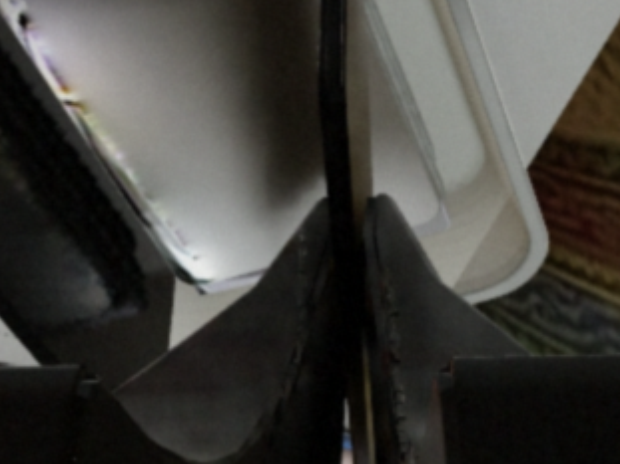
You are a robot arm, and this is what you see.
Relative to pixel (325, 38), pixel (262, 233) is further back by 7.9 in.
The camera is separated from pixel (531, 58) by 11.8 in.
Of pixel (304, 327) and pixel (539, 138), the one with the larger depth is pixel (539, 138).
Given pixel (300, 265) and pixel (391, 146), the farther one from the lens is pixel (391, 146).
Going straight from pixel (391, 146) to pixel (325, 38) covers 7.2 in.
